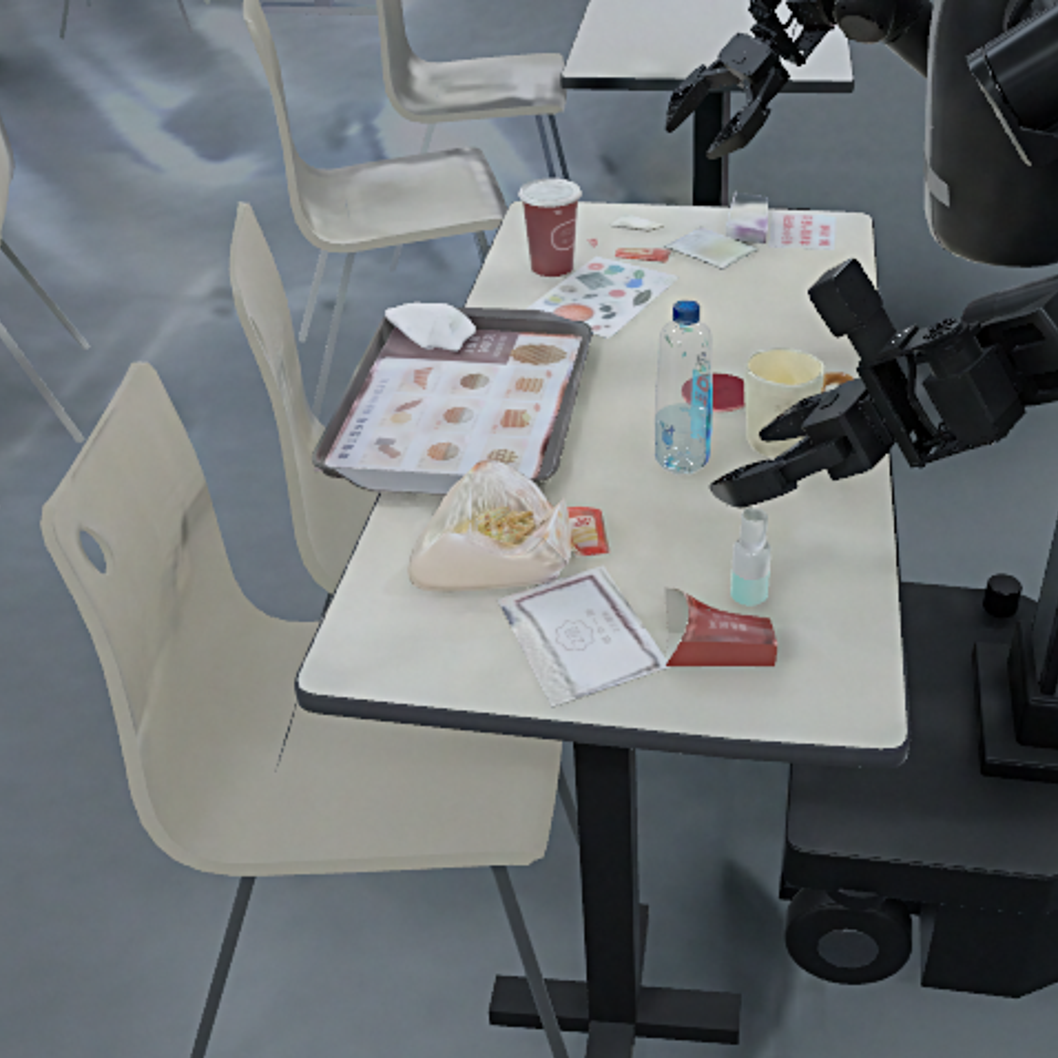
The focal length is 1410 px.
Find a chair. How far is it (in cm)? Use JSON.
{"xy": [397, 218], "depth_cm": 303.8}
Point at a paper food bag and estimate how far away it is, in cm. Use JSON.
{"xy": [457, 545], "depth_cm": 146.7}
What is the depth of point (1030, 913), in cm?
179.9
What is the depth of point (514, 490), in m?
1.561
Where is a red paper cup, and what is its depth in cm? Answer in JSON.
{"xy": [558, 242], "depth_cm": 204.8}
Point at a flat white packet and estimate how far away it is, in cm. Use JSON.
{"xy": [587, 612], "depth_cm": 145.6}
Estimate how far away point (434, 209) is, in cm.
306.0
